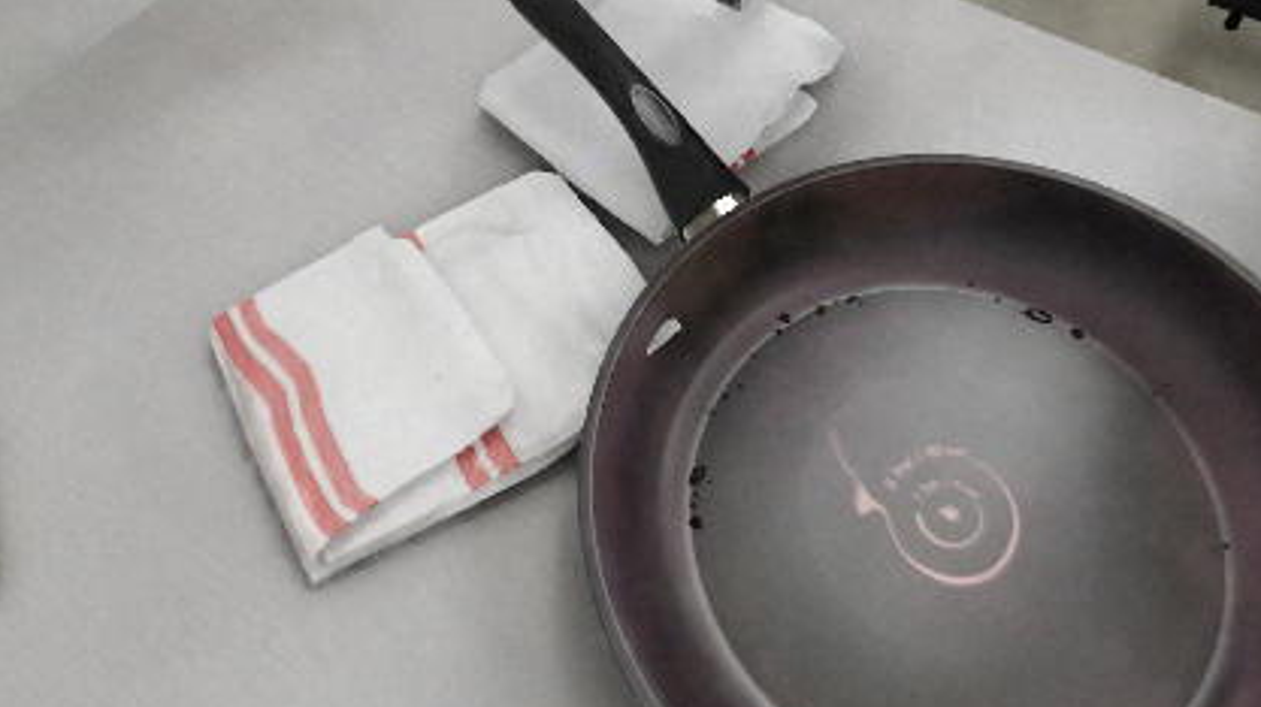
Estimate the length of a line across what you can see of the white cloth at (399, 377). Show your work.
Physical size: about 19.7 cm
Opposite edges: (254, 450), (631, 262)
Size in the image = sqrt((631 - 254)^2 + (450 - 262)^2) = 421 px
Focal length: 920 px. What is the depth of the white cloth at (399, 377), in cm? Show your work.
Distance = focal length * physical size / size in the image = 920 * 19.7 / 421 = 43.0 cm
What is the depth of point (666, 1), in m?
0.579
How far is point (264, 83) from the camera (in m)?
0.586
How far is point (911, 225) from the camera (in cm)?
46.9
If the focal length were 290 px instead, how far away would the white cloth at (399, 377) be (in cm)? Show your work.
Distance = focal length * physical size / size in the image = 290 * 19.7 / 421 = 13.6 cm
